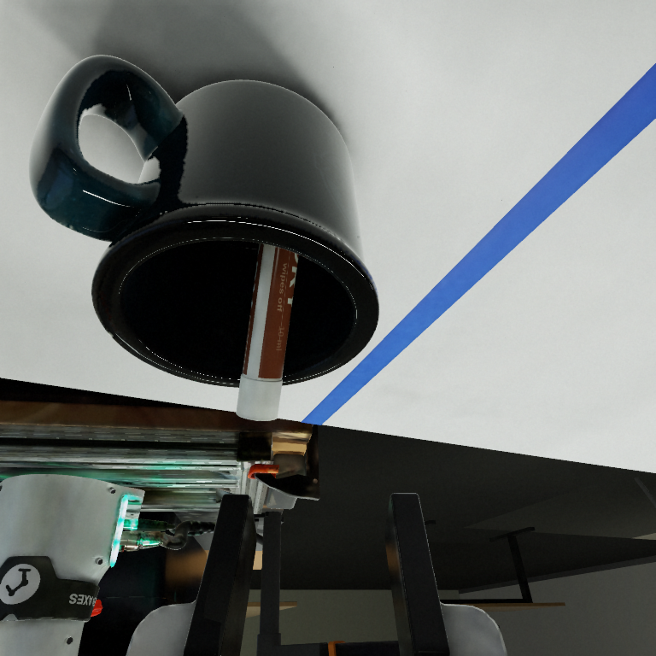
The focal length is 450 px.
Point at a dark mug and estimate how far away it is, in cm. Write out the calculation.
Location: (251, 186)
Endpoints: (35, 198), (363, 254)
Size in pixels = sqrt((363 - 35)^2 + (254 - 198)^2) = 333 px
Physical size: about 10.2 cm
Distance from the camera = focal length * physical size / size in pixels = 450 * 10.2 / 333 = 13.8 cm
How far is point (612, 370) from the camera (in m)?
0.402
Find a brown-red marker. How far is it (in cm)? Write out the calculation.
Location: (282, 266)
Endpoints: (247, 330), (287, 335)
Size in pixels = sqrt((287 - 247)^2 + (335 - 330)^2) = 40 px
Physical size: about 1.7 cm
Distance from the camera = focal length * physical size / size in pixels = 450 * 1.7 / 40 = 19.1 cm
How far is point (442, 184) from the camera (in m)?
0.231
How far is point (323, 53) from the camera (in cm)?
17.7
